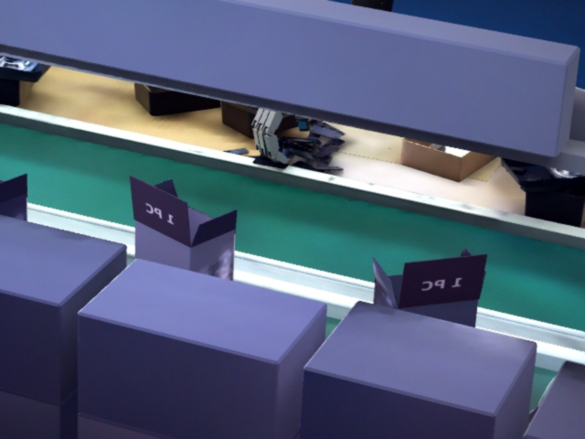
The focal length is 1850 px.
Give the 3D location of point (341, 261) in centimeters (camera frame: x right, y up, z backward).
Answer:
(10.8, -9.2, -407.7)

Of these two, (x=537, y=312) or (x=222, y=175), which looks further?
(x=222, y=175)

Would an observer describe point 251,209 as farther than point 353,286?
Yes

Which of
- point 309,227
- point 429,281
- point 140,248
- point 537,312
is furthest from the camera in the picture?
point 309,227

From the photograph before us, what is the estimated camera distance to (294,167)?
4440 millimetres

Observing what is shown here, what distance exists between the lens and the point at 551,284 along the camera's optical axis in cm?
402.6

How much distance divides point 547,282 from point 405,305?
2.573ft

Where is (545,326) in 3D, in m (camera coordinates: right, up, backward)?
(0.518, -0.220, -3.788)

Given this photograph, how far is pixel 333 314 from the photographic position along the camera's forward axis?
3.842 meters

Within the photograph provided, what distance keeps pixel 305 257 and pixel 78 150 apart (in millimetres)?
760

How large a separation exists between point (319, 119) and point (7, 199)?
63.7 cm

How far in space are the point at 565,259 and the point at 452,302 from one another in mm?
838

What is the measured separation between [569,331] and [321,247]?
0.639 metres

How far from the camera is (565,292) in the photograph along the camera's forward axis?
399.8 cm

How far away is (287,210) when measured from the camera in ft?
14.080

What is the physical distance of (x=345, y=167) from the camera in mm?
4505

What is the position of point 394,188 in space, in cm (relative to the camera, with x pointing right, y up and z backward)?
(24.1, 7.2, -436.1)

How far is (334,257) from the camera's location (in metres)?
4.091

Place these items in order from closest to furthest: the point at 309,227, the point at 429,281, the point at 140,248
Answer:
1. the point at 429,281
2. the point at 140,248
3. the point at 309,227

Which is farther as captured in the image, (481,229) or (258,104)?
(481,229)

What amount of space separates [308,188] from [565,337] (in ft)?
2.881

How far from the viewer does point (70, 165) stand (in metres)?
4.459

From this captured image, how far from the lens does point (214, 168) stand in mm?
4477
